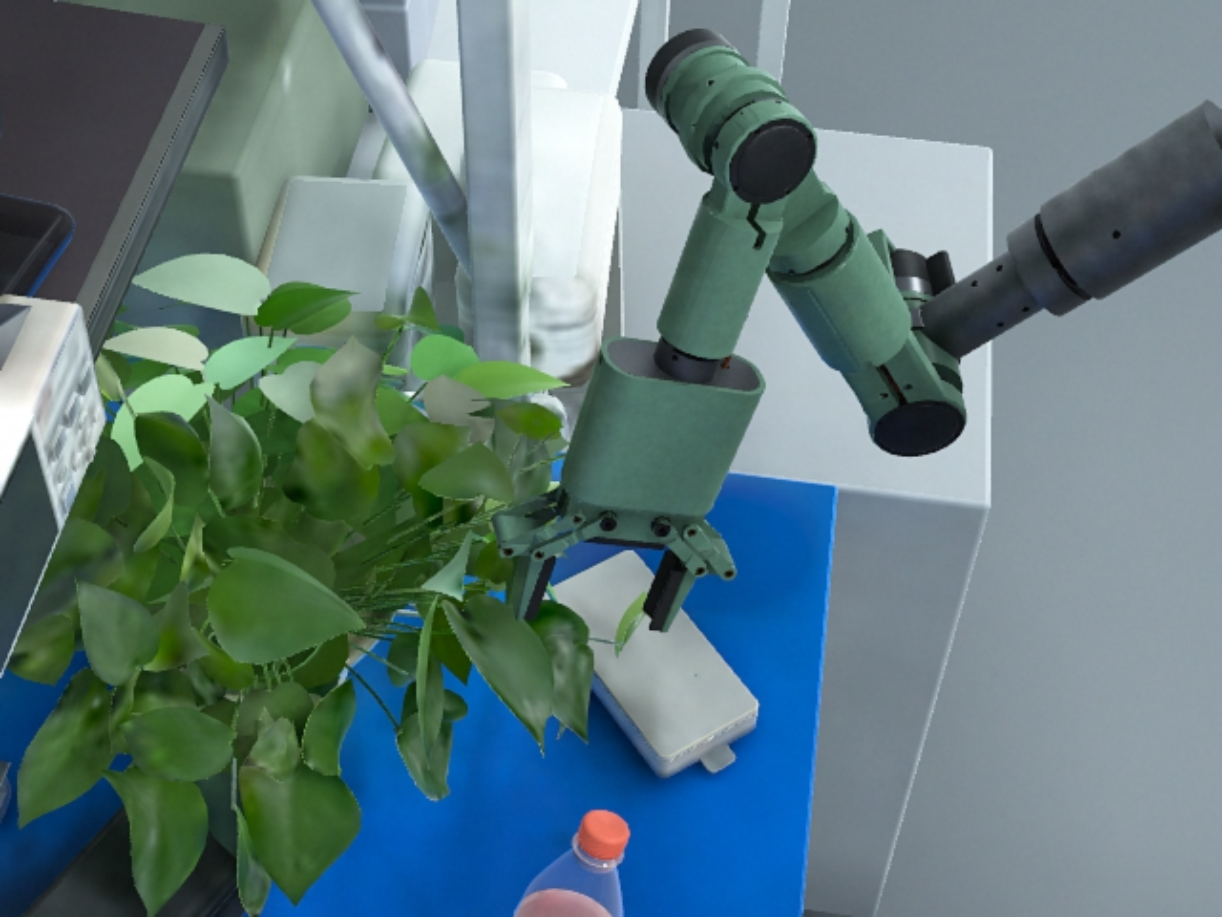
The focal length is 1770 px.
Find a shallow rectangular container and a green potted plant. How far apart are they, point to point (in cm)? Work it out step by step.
Shallow rectangular container: pixel (711, 751), depth ~ 133.0 cm
Green potted plant: pixel (268, 530), depth ~ 118.8 cm
Gap in the image plane ~ 35.0 cm
Depth gap = 133.0 - 118.8 = 14.2 cm
Distance = sqrt(gap in the image plane**2 + depth gap**2) = sqrt(35.0**2 + 14.2**2) = 37.8 cm
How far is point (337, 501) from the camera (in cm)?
117.0
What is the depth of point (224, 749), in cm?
108.5
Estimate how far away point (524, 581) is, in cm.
107.7
